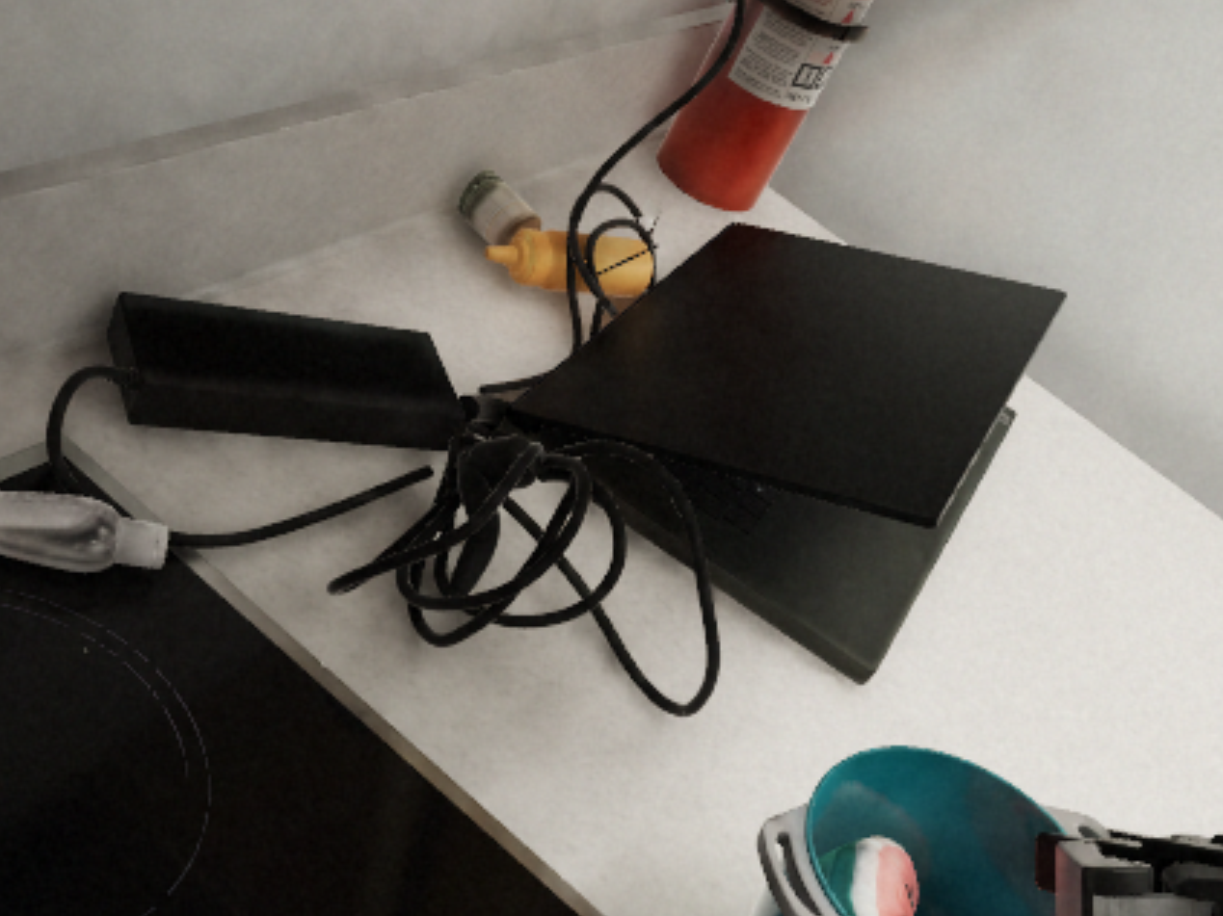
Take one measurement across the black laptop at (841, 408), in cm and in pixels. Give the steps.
Actual size ≈ 23.7 cm
Opposite edges: (656, 285), (974, 496)
Size in the image = sqrt((974 - 656)^2 + (496 - 285)^2) = 382 px
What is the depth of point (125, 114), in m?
0.762
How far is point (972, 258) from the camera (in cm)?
129.7
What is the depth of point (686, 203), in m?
1.215
